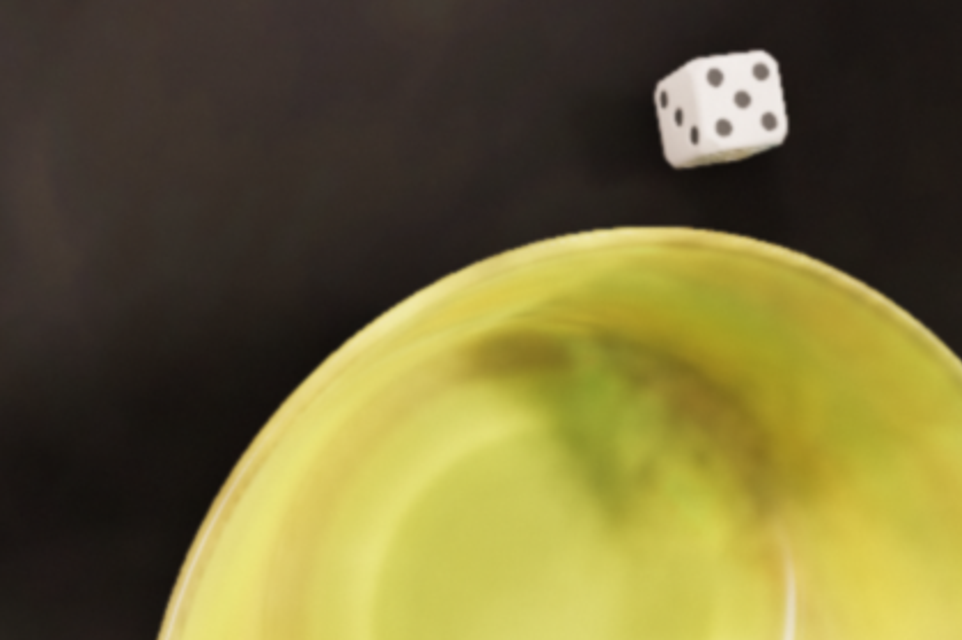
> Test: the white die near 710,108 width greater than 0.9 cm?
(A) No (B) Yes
(B)
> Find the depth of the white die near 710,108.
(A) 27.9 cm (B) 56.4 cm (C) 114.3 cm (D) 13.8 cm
(D)
